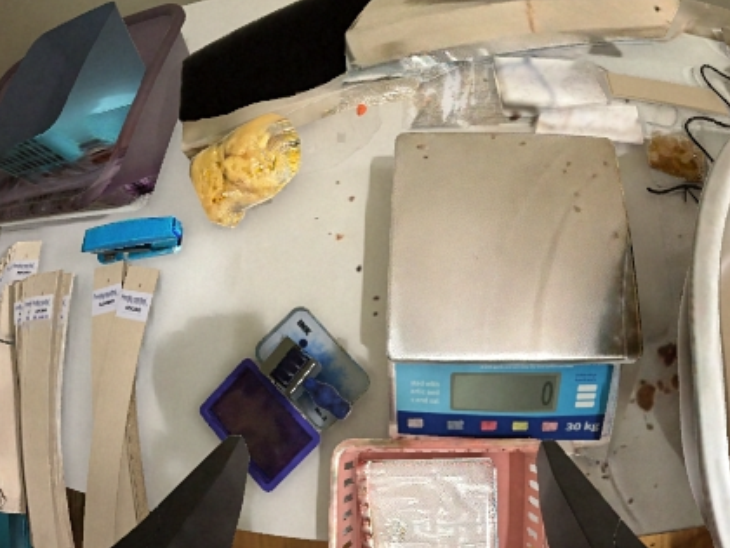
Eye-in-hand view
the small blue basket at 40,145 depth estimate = 348 mm
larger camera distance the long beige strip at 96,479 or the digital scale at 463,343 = The long beige strip
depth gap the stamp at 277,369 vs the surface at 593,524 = 309 mm
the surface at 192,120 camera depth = 473 mm
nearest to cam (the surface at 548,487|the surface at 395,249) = The surface at 548,487
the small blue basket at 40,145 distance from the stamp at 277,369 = 318 mm
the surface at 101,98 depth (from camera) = 395 mm
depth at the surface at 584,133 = 437 mm
